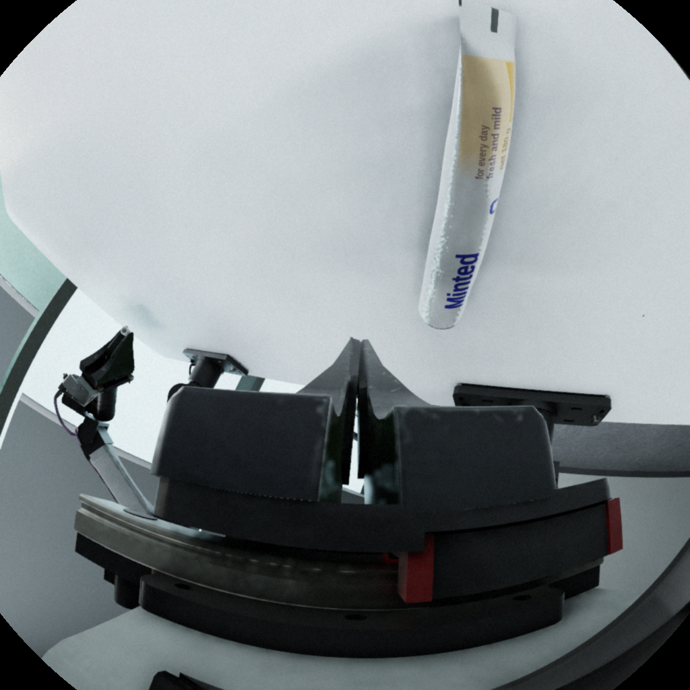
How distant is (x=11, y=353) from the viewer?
26.61 inches

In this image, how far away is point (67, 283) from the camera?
0.882 m

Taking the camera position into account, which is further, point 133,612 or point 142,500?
point 142,500

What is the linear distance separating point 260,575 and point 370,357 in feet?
0.303

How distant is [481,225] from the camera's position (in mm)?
129

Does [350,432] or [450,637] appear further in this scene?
[350,432]

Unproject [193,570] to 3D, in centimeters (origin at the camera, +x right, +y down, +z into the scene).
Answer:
(-1.9, 2.8, 2.7)

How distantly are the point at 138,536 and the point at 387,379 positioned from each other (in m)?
0.078

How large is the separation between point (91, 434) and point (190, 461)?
0.661m

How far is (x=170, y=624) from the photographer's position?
0.017 m

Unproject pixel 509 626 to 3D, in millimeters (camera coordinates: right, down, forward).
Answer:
(17, 29, 18)

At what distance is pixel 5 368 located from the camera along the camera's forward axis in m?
0.649

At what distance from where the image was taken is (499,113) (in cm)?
8.0

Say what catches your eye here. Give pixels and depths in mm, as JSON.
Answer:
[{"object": "silver white toothpaste tube", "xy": [478, 115], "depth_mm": 81}]

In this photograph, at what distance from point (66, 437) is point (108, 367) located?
0.997 m

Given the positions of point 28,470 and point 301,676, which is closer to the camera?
point 301,676

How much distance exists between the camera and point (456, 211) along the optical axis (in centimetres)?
12.4

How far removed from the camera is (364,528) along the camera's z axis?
2.6 centimetres
